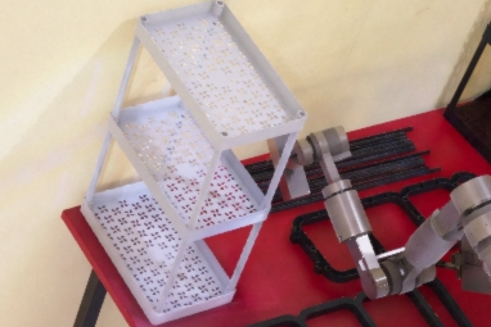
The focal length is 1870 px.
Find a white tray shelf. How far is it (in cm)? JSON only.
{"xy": [187, 101], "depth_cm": 364.5}
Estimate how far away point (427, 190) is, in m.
4.47
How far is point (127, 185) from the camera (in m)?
4.18
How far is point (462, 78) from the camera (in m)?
4.59
